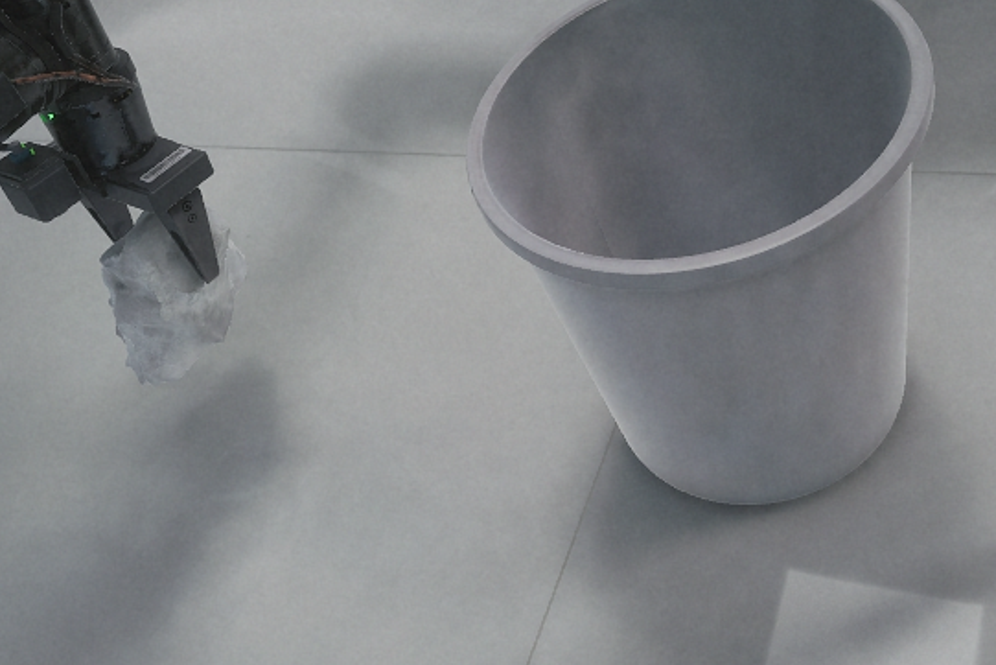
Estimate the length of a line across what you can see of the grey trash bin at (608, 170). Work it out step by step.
Actual size ≈ 21.3 cm
Edges: (475, 202), (909, 246)
Size in the image = √((909 - 475)² + (246 - 202)²) = 436 px
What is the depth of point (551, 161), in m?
0.65
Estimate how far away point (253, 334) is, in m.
0.89
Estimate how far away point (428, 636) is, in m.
0.68
